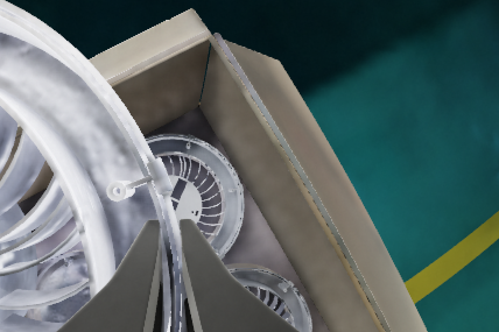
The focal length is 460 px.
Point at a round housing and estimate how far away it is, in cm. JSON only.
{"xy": [231, 179], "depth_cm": 52.4}
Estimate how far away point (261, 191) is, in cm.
45.2
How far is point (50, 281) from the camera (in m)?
0.514
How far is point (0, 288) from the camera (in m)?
0.103
